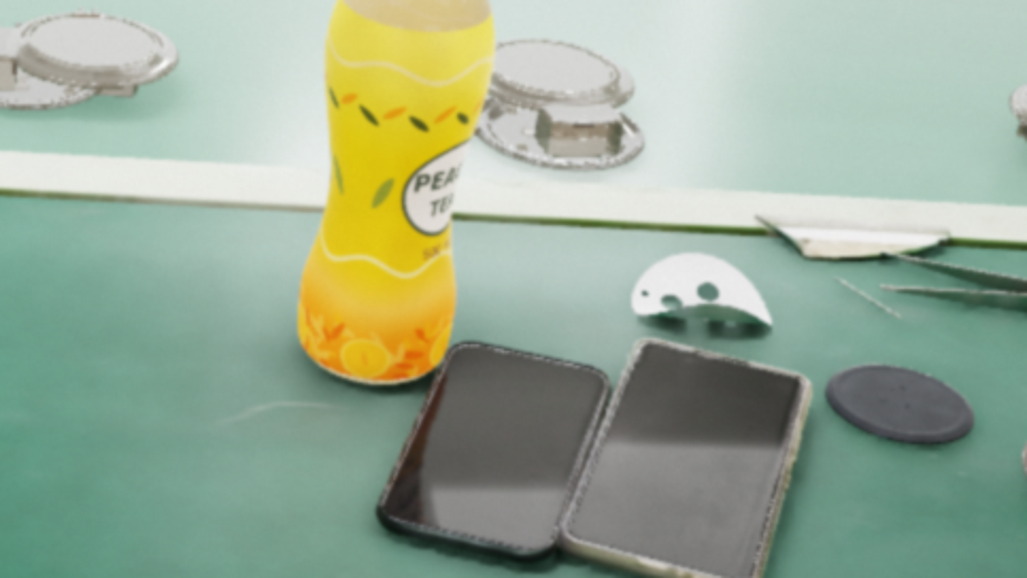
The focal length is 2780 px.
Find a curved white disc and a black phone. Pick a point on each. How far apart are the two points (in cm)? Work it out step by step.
Curved white disc: at (702, 268), depth ≈ 129.4 cm
Black phone: at (655, 449), depth ≈ 114.2 cm
Offset in the image plane ≈ 7.7 cm
Depth offset = 129.4 − 114.2 = 15.2 cm
Straight-line distance = √(offset in the image plane² + depth offset²) = √(7.7² + 15.2²) = 17.0 cm
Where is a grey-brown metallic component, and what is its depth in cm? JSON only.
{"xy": [115, 52], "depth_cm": 144.8}
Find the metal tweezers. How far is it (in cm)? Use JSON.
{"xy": [1021, 298], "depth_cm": 130.3}
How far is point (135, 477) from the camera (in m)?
1.11
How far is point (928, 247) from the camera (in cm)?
134.8
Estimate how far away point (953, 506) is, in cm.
114.6
